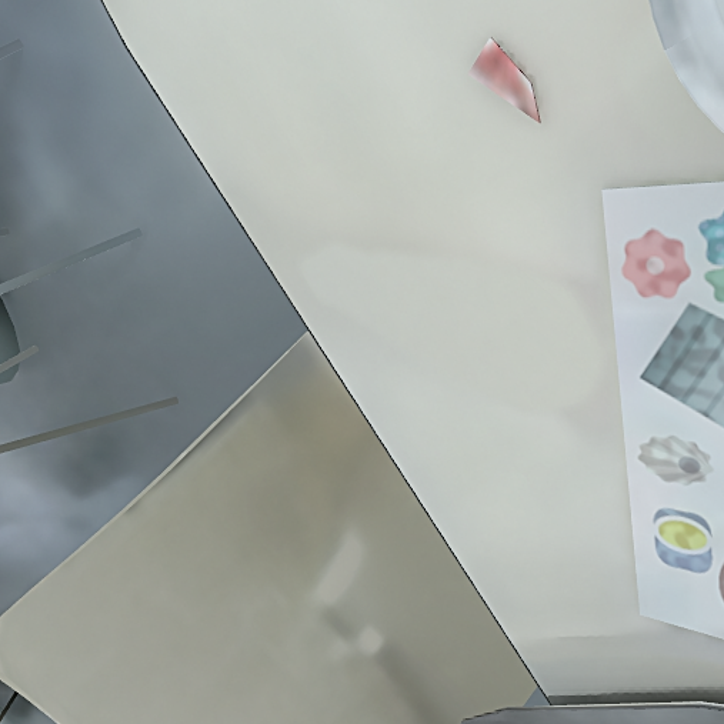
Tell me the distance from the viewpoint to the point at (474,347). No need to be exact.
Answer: ~0.37 m
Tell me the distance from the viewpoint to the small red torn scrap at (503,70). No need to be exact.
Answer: ~0.30 m
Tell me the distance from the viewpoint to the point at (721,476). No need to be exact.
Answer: ~0.33 m
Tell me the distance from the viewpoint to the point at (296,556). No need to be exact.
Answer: ~0.73 m
